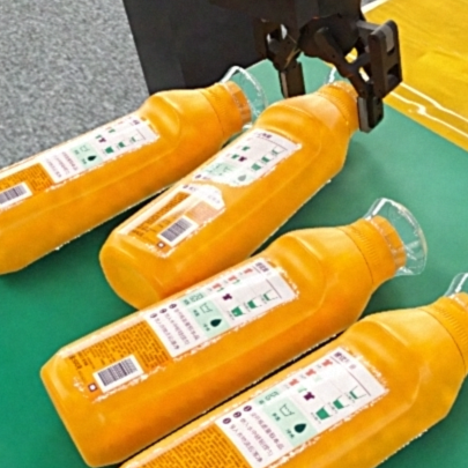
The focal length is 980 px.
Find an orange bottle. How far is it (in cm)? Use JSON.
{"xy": [155, 251], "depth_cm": 72.8}
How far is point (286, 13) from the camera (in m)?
0.718
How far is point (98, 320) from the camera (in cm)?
78.3
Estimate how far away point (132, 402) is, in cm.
64.0
